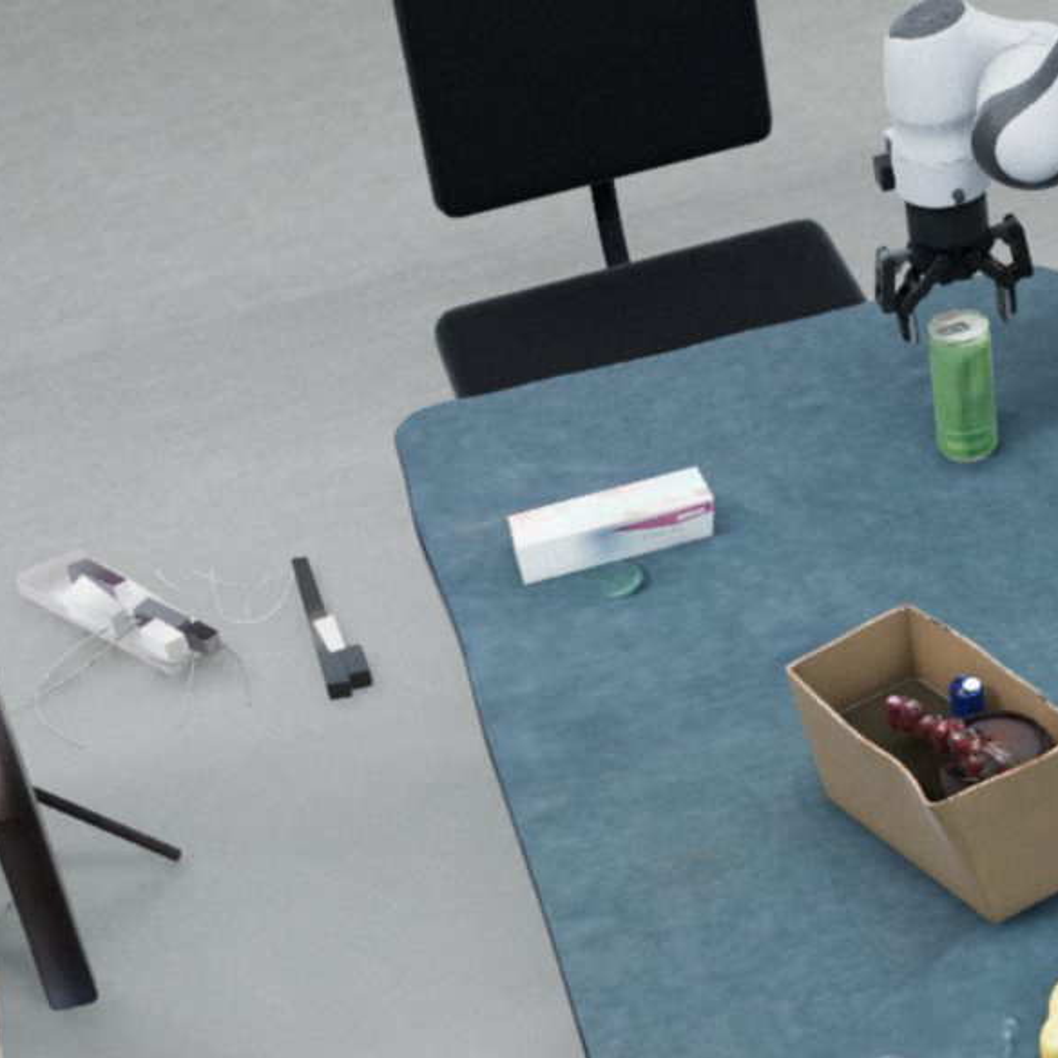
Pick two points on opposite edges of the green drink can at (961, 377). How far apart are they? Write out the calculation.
Physical size ≈ 15.0 cm
Opposite edges: (957, 309), (968, 461)
Size in the image = √((968 − 957)² + (461 − 309)²) = 152 px
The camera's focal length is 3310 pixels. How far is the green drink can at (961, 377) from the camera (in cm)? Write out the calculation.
Distance from the camera = focal length × physical size ÷ size in the image = 3310 × 15.0 ÷ 152 = 326.6 cm
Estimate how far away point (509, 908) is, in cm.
393.6
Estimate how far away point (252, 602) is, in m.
4.521
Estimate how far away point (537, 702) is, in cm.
302.9
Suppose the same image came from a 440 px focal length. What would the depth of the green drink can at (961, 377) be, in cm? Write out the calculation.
Distance from the camera = focal length × physical size ÷ size in the image = 440 × 15.0 ÷ 152 = 43.4 cm
